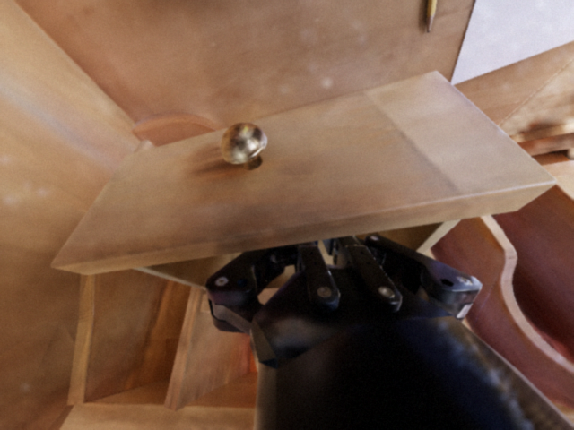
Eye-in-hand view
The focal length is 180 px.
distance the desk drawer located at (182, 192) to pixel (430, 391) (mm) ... 109
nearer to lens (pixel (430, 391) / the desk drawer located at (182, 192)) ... pixel (430, 391)
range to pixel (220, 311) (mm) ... 84
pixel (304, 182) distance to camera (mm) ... 78
